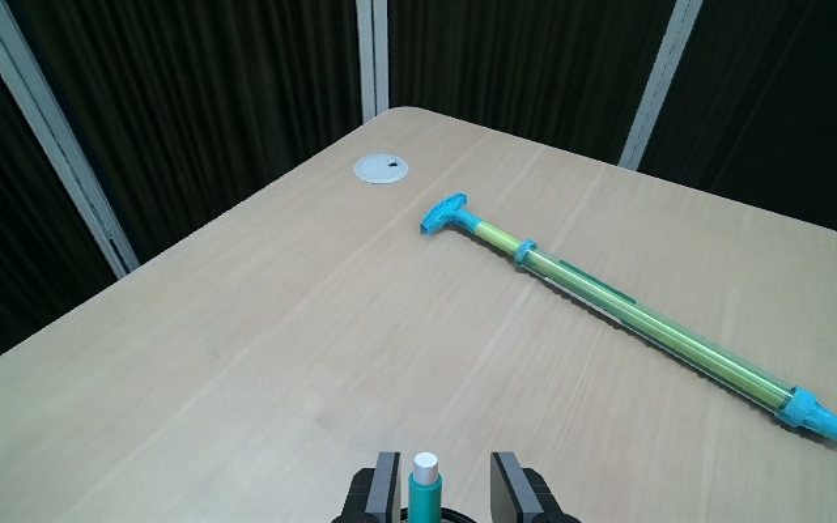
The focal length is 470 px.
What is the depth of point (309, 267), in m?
0.502
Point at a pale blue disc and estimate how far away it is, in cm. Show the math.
Position in the image: (396, 168)
Opposite edges: (355, 169), (406, 169)
Apparent size = 406 − 355 = 51 px
Real size ≈ 7.0 cm
Distance = focal length × real size / apparent size = 470 × 7.0 / 51 = 64.5 cm
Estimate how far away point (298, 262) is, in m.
0.508
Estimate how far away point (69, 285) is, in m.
0.814
